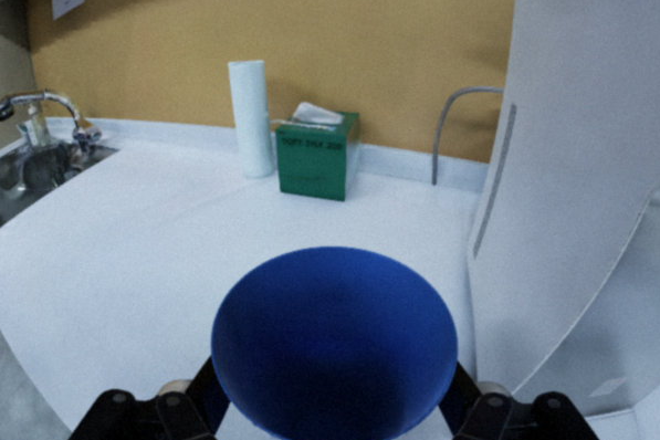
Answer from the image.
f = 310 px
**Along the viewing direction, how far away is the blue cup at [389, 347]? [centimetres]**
14.9

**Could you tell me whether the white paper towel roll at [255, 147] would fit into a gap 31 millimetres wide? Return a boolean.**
false

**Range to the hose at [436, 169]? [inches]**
21.1

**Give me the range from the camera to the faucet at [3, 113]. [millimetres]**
479

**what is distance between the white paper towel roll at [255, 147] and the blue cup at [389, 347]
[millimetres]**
462

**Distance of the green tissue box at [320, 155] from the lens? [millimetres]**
481

